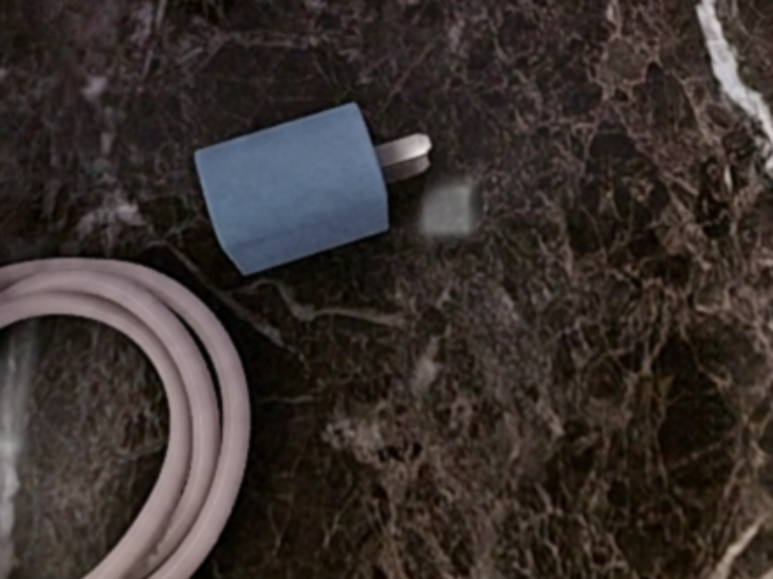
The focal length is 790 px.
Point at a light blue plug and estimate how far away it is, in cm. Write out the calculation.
Position in the image: (279, 178)
Edges: (210, 216), (431, 148)
Apparent span = √((431 - 210)² + (216 - 148)²) = 231 px
Physical span ≈ 5.9 cm
Distance = focal length · physical span / apparent span = 790 · 5.9 / 231 = 20.2 cm
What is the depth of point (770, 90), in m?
0.240
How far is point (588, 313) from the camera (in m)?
0.220
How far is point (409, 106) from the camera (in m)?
0.242
